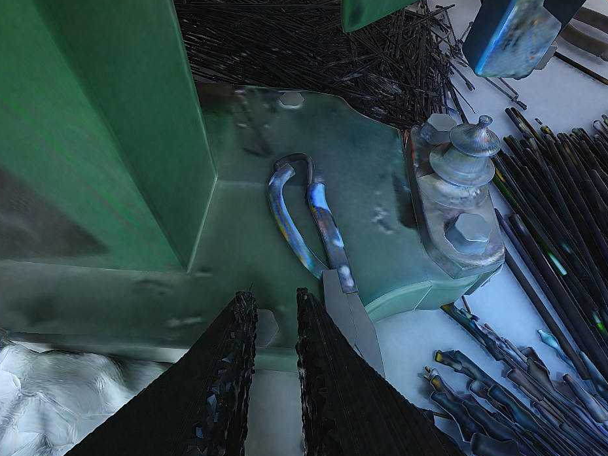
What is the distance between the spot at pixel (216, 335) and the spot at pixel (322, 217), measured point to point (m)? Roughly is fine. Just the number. 0.08
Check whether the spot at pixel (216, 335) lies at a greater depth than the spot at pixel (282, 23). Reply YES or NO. NO
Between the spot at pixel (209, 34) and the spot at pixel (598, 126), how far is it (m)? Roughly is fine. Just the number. 0.26
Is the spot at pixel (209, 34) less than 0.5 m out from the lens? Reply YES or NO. YES
